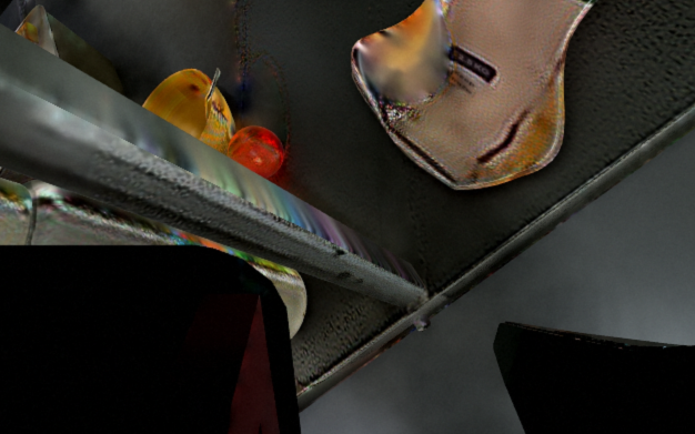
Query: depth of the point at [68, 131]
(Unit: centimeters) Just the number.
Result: 10.5
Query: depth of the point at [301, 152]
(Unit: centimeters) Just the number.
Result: 39.9
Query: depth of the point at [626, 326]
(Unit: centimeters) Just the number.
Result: 25.3
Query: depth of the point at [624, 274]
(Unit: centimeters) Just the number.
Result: 26.1
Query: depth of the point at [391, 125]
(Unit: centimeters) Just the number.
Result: 33.2
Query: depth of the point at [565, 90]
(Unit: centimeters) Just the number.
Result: 29.5
